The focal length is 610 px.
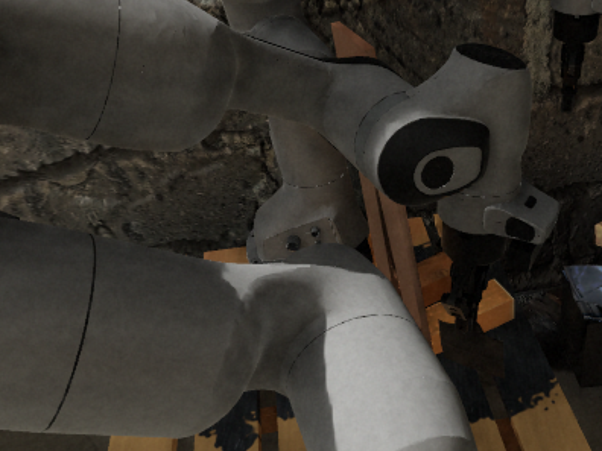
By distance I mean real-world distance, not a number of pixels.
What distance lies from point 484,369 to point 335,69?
434 mm

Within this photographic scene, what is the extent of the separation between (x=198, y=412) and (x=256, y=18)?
715 millimetres

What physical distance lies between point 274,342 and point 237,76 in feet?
0.74

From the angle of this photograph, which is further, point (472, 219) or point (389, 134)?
point (472, 219)

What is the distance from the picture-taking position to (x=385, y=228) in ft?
2.95

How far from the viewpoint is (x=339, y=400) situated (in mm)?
385

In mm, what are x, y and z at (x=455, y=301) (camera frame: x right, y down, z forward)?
(169, 83, 661)

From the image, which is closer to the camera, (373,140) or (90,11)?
(90,11)

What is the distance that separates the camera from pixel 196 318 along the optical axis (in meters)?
0.36

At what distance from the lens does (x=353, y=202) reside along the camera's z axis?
110.7 centimetres

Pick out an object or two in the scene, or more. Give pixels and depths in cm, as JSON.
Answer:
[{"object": "dark sandpaper sheet", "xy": [462, 345], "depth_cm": 77.5}]

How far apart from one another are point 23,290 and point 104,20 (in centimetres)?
16.7

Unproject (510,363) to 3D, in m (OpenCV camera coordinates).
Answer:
(0.315, 0.210, 0.883)

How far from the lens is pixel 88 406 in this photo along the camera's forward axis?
1.122 ft

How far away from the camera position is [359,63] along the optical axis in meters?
0.62

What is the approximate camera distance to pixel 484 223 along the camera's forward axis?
612mm

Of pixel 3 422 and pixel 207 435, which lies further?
pixel 207 435

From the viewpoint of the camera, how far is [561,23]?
953 mm
